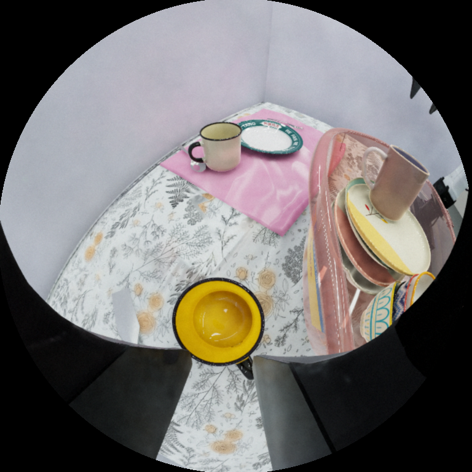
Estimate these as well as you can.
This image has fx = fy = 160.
Gripper pointing at the yellow cup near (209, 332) with under 5 centimetres of offset from its axis? Yes or no?

No

Going 20 centimetres along the direction the fingers point: short of the metal spatula still? Yes or no?

No

Do I correct left or right to get aligned with the metal spatula?

Should be left.

To get the tool pointing straight at the cream mug near (216, 153), which way do I go and by how much?

3.0 centimetres to the left and 20.4 centimetres up, roughly.

Follow the gripper's pointing line: does it get within 1.8 centimetres of the spot at (216, 292)? Yes or no?

No

how to center the jaws on the mug near (410, 180)? left or right, up or down, how much

Adjust 27.0 centimetres to the right and 13.7 centimetres up.

how far ahead of the gripper tips is the cream mug near (216, 153) along its axis

Looks like 23.4 centimetres.

Quick one: fingertip distance to the spot at (281, 166)?

Approximately 37.6 centimetres.

